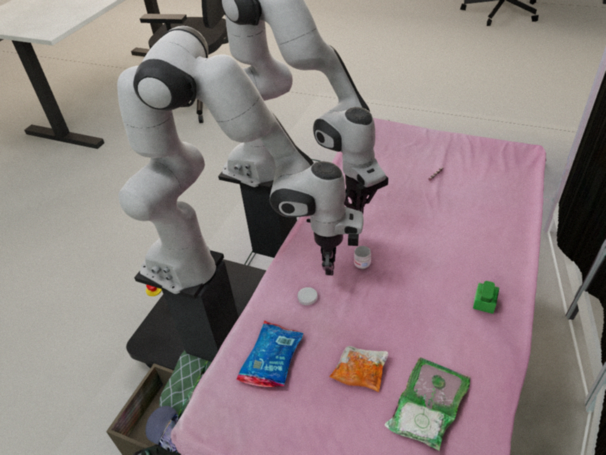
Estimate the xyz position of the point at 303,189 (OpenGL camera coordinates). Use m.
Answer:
(0.001, 0.088, -1.225)

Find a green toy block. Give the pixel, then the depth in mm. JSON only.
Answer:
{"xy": [484, 302], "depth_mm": 1361}

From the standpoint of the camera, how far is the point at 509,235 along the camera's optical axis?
157.9 centimetres

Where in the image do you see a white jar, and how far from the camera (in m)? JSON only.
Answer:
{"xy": [363, 252], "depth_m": 1.542}

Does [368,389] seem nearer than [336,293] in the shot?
Yes

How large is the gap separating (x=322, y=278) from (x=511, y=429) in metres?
0.607

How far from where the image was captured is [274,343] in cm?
132.6

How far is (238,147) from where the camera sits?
183.6 cm

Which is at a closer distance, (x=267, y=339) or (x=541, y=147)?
(x=267, y=339)

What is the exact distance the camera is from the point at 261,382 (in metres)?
1.264

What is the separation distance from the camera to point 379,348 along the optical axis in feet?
4.355

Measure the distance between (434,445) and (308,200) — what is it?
1.947 ft

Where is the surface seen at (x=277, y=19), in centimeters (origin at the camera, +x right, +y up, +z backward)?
(-6.2, 50.9, -130.0)

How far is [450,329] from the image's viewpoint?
53.29 inches

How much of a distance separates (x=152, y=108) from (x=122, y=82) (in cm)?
11.5

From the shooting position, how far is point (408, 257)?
5.065ft

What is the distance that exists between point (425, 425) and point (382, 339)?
0.819 ft

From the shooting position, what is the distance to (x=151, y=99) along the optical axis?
1.024m

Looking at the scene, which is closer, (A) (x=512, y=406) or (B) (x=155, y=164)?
(A) (x=512, y=406)
